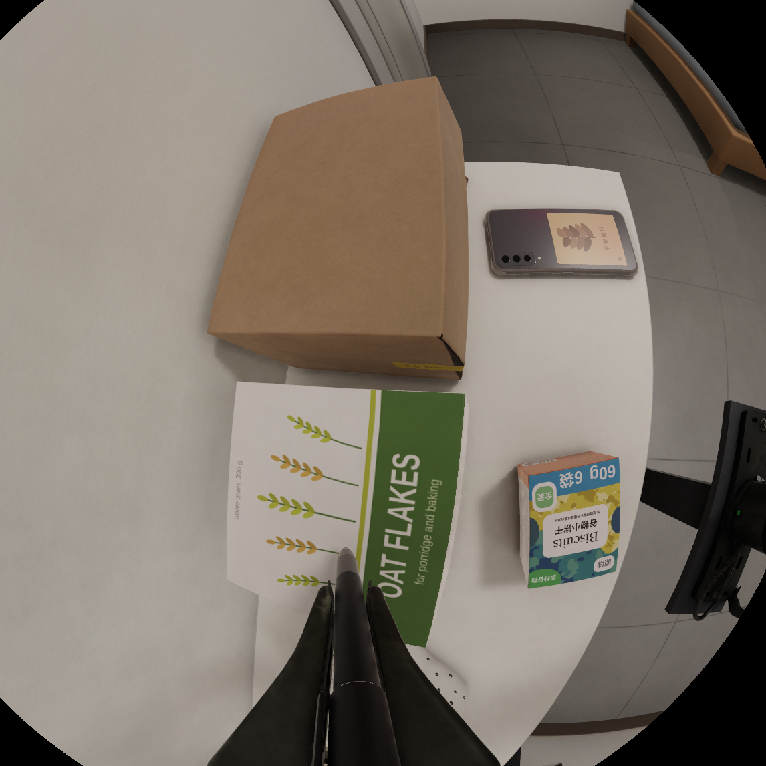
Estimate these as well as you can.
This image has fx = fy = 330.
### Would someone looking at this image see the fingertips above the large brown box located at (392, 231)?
No

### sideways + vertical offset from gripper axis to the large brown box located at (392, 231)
Right 3.0 centimetres; up 12.2 centimetres

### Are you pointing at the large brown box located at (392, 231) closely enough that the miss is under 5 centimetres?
No

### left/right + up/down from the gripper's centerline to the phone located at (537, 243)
Right 19.7 centimetres; up 13.1 centimetres

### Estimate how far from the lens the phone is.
27.1 centimetres

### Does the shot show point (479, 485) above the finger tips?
Yes

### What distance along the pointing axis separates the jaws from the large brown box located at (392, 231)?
15.0 centimetres

